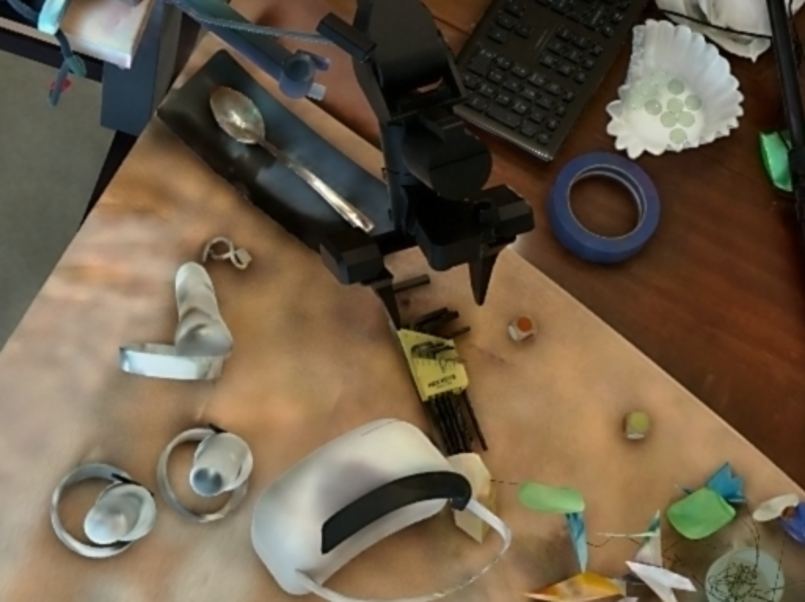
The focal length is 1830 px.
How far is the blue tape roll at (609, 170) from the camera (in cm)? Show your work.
Physical span ≈ 10.8 cm
Edge pixels: (557, 177), (649, 238)
Span in pixels = √((649 − 557)² + (238 − 177)²) = 110 px
Distance = focal length × physical span ÷ span in pixels = 1830 × 10.8 ÷ 110 = 179.7 cm
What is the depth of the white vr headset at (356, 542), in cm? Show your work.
Physical span ≈ 18.0 cm
Edge pixels: (290, 592), (453, 470)
Span in pixels = √((453 − 290)² + (592 − 470)²) = 204 px
Distance = focal length × physical span ÷ span in pixels = 1830 × 18.0 ÷ 204 = 161.5 cm
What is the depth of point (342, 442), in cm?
161.9
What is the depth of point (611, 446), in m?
1.733
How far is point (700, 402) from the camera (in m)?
1.762
